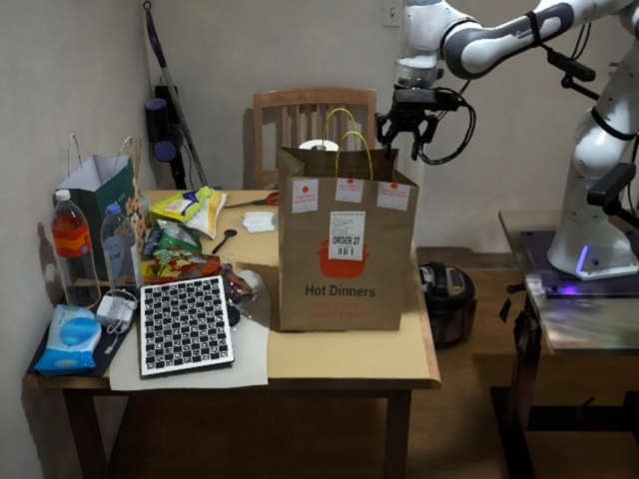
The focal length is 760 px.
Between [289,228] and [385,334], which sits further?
[385,334]

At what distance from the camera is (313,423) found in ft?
8.527

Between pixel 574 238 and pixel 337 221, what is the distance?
620 millimetres

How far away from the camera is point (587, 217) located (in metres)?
1.842

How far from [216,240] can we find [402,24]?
89.5 cm

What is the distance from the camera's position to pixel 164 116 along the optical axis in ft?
9.308

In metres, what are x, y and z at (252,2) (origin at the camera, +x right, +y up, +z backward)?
(-0.248, 0.871, -2.795)

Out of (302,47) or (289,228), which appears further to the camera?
(302,47)

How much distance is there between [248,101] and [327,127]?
332mm

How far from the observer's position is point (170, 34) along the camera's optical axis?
9.375 feet

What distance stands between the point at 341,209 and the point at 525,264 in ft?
1.942

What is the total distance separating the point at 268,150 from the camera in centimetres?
310.2

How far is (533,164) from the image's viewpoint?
312.4cm

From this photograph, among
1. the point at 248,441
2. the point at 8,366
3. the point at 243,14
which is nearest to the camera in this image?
the point at 8,366

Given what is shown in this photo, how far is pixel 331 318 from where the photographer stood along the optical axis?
1.790 metres

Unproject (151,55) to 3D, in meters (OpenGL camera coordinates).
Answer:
(-0.641, 0.702, -2.900)

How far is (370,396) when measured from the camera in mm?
1752
